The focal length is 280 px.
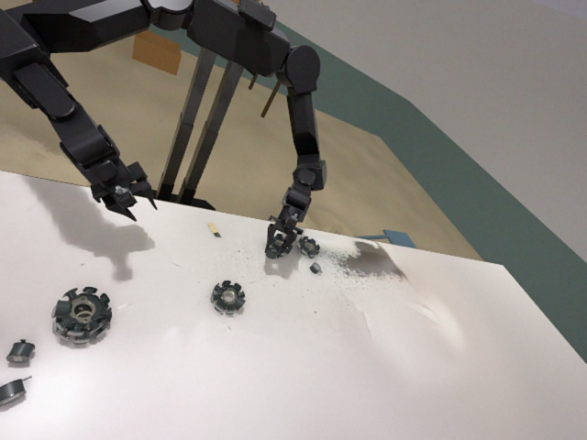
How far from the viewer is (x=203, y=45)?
0.76 meters

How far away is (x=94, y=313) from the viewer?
0.52m

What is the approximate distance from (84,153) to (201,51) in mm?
609

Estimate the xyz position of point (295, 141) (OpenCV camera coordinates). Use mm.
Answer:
(8, -285, 1026)

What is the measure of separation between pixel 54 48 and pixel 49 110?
11.17 inches

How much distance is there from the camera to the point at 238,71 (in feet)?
3.12

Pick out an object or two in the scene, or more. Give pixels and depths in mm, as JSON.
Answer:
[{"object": "loose coil", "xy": [18, 356], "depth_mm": 441}, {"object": "dark grey toothed ring", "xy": [225, 287], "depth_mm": 717}]

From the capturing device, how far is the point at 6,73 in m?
0.51

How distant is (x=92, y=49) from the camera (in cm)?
65.8

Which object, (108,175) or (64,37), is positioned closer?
(108,175)

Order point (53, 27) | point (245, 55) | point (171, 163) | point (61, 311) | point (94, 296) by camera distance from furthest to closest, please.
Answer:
1. point (171, 163)
2. point (245, 55)
3. point (53, 27)
4. point (94, 296)
5. point (61, 311)

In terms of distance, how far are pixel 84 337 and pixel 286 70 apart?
2.717 feet

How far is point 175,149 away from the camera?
3.624ft

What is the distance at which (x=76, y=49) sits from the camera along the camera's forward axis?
2.143 ft

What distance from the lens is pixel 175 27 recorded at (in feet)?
2.48

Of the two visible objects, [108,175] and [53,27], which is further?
[53,27]

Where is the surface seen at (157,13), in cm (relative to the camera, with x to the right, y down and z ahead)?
(-32.4, -49.3, 67.3)

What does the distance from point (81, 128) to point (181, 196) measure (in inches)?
32.24
